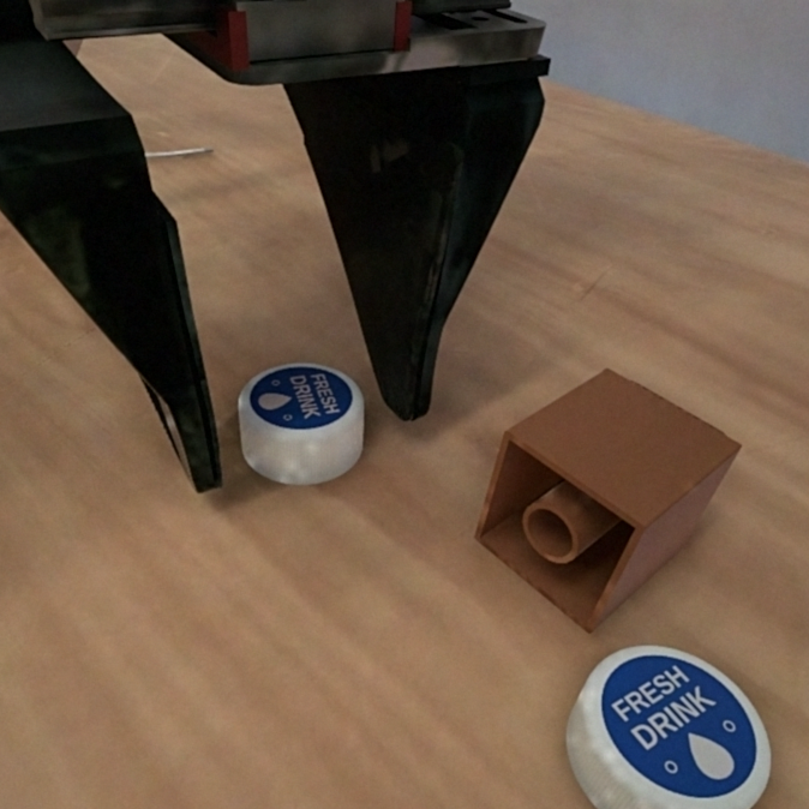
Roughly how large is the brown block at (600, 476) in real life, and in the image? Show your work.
Physical size ≈ 4.8 cm
Opposite edges: (534, 589), (651, 391)
Apparent size = sqrt((651 - 534)^2 + (589 - 391)^2) = 230 px
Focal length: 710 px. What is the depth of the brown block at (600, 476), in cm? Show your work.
Distance = focal length * physical size / apparent size = 710 * 4.8 / 230 = 14.8 cm
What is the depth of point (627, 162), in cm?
34.1
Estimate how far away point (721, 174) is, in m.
0.336
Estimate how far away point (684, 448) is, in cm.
13.7
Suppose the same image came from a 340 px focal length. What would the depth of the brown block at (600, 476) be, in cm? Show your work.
Distance = focal length * physical size / apparent size = 340 * 4.8 / 230 = 7.1 cm
